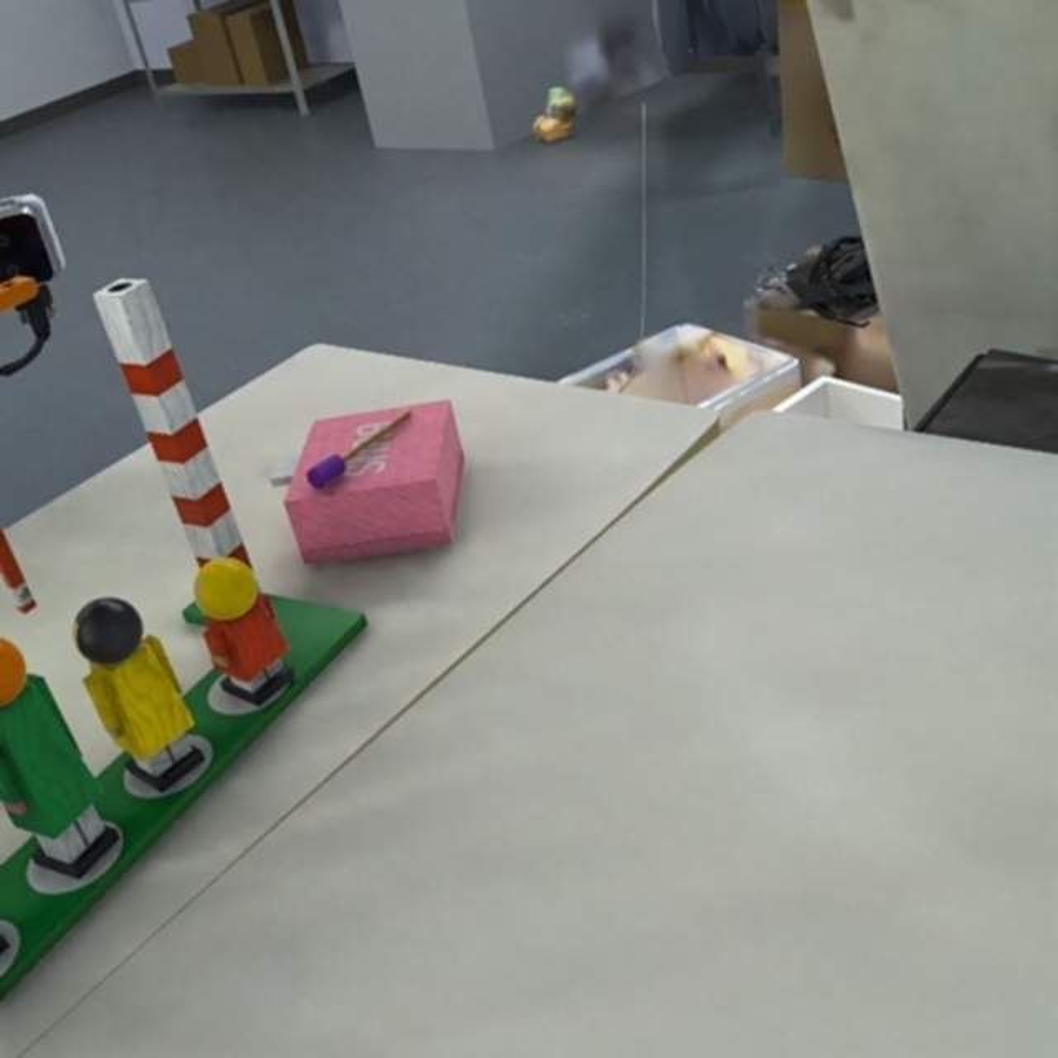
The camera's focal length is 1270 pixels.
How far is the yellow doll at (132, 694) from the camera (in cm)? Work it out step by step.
Physical size ≈ 3.9 cm
Edge pixels: (95, 710), (175, 676)
Size in pixels = √((175 − 95)² + (710 − 676)²) = 87 px
Depth = focal length × physical size ÷ size in pixels = 1270 × 3.9 ÷ 87 = 56.9 cm
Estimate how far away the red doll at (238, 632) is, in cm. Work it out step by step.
Physical size ≈ 4.0 cm
Edge pixels: (206, 644), (277, 618)
Size in pixels = √((277 − 206)² + (644 − 618)²) = 76 px
Depth = focal length × physical size ÷ size in pixels = 1270 × 4.0 ÷ 76 = 66.8 cm
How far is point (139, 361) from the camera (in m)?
0.637
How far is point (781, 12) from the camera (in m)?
1.541
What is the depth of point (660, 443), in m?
0.813
